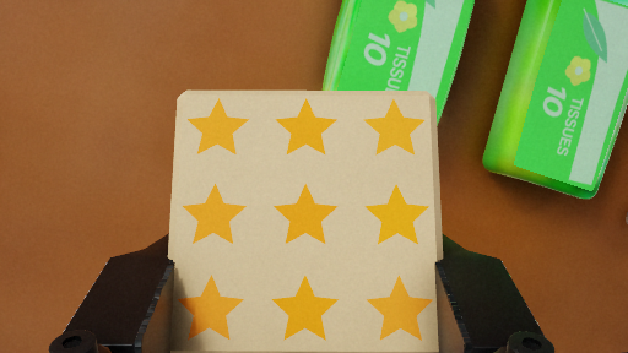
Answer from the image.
- pixel (x=454, y=134) distance from lens (centimetres): 25.0
- pixel (x=339, y=44) or pixel (x=133, y=349) nearer camera: pixel (x=133, y=349)
- depth of pixel (x=229, y=324) (centimetres): 10.8
- pixel (x=104, y=325) z-depth (centimetres): 9.3
- camera depth of pixel (x=467, y=129) (centimetres): 25.0
- pixel (x=133, y=349)–pixel (x=339, y=44) distance (centimetres): 15.9
